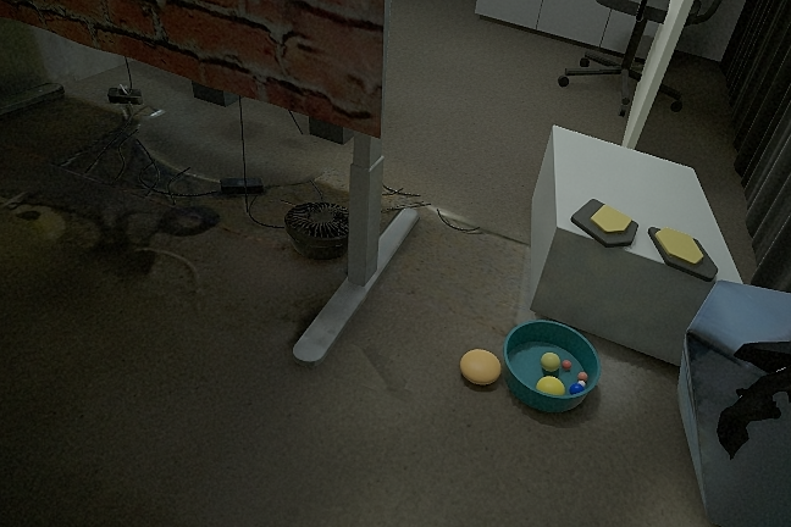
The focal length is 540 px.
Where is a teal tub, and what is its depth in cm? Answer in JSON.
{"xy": [569, 342], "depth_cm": 138.5}
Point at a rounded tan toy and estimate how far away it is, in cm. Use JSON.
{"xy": [485, 362], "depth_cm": 127.9}
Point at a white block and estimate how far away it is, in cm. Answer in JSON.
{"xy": [604, 210], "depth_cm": 134.6}
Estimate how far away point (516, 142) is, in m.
2.245
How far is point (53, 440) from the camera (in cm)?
102.7
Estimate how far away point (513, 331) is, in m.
1.333
